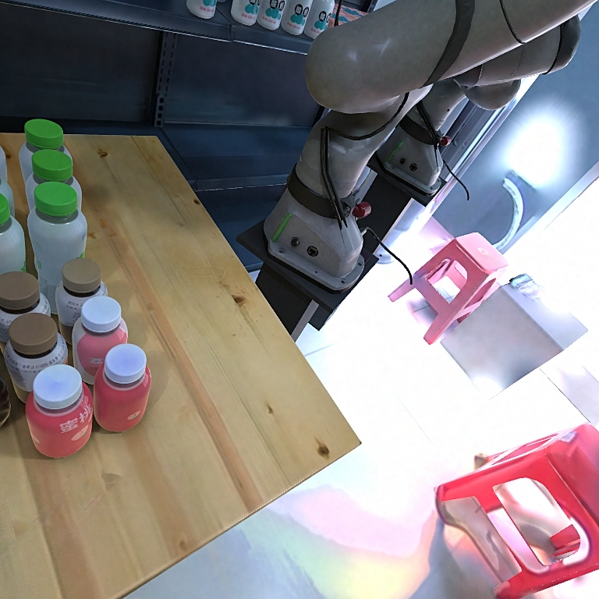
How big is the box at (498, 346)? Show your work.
Real span ≈ 50.9 cm
Edges: (466, 374), (555, 298)
Span in pixels = √((555 - 466)² + (374 - 298)²) = 117 px
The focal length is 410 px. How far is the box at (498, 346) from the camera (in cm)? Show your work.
Distance = focal length × real span / span in pixels = 410 × 50.9 / 117 = 178.4 cm
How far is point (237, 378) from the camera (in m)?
0.590
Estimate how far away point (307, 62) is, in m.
0.541
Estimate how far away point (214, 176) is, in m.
1.244
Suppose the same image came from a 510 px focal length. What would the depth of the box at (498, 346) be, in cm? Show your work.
Distance = focal length × real span / span in pixels = 510 × 50.9 / 117 = 221.9 cm
